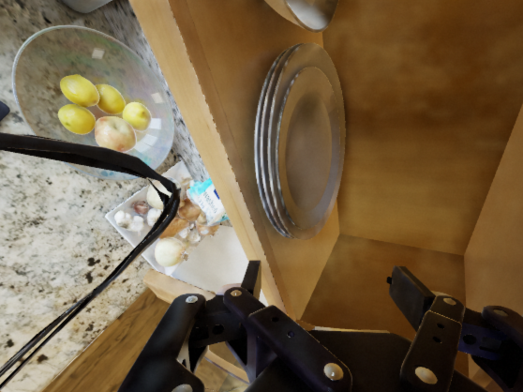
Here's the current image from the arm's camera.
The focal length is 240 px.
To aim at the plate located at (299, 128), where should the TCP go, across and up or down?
Left 0.4 in; up 4.4 in
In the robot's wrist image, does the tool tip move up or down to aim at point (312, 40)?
Up
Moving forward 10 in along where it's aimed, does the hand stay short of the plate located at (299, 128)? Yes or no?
No
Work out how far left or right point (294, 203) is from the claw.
Left 0.6 in
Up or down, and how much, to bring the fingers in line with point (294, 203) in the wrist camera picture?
Up 0.6 in
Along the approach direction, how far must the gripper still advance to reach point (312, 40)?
10.8 in
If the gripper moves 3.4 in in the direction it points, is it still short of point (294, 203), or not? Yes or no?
Yes
